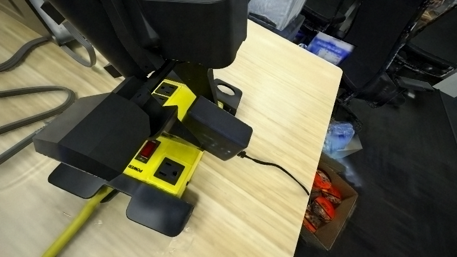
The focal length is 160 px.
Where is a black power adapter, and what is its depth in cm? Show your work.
Position in the image: (210, 127)
Edge pixels: (185, 113), (243, 149)
Size in pixels = √((243 - 185)² + (149 - 113)²) = 68 px
Real size ≈ 7.2 cm
Distance from the camera = focal length × real size / size in pixels = 160 × 7.2 / 68 = 16.9 cm
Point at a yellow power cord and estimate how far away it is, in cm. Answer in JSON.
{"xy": [93, 200], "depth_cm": 17.8}
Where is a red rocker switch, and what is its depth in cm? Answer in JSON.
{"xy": [147, 147], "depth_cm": 20.0}
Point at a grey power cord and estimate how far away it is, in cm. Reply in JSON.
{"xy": [56, 110], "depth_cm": 24.0}
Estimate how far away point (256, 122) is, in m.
0.311
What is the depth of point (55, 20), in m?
0.099
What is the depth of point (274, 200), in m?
0.241
